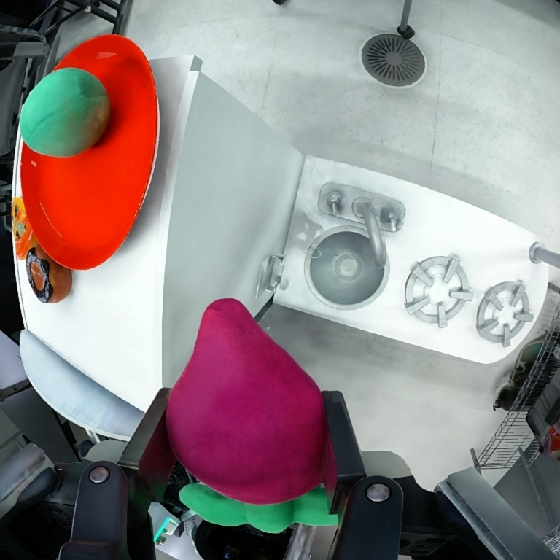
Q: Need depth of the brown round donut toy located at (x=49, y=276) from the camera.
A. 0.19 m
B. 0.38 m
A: A
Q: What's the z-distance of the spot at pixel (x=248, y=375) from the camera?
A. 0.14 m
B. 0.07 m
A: B
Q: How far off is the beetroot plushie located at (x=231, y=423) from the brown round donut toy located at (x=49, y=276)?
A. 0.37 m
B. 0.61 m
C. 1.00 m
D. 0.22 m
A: D
